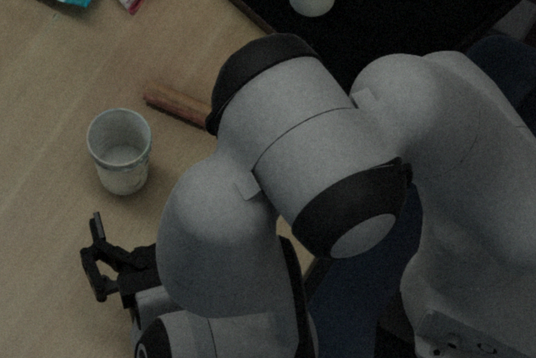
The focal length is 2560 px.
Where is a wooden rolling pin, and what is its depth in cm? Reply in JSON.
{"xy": [163, 92], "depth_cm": 298.8}
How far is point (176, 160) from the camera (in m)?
2.98
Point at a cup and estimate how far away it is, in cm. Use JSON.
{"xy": [122, 127], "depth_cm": 293.4}
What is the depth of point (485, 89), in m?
2.57
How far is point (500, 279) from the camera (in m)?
2.73
